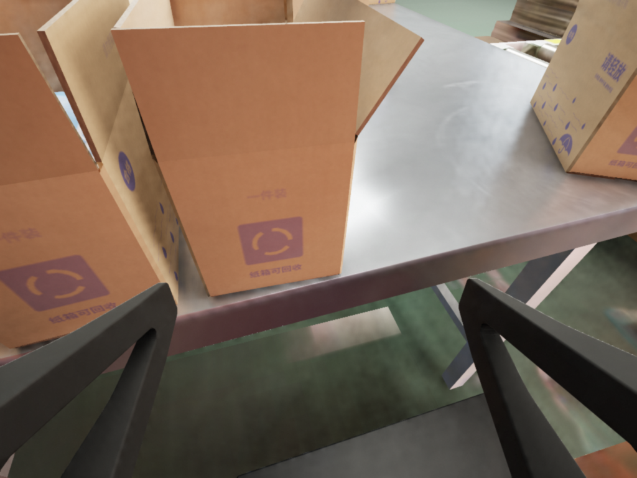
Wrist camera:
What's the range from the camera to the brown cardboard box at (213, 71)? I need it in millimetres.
112 mm
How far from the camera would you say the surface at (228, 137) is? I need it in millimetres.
130 mm
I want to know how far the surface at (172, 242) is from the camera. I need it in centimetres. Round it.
21 cm
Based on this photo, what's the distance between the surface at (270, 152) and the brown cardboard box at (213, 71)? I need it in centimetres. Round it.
4 cm
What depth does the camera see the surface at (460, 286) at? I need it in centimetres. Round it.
110 cm
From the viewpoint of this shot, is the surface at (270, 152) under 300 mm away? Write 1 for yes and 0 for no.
1
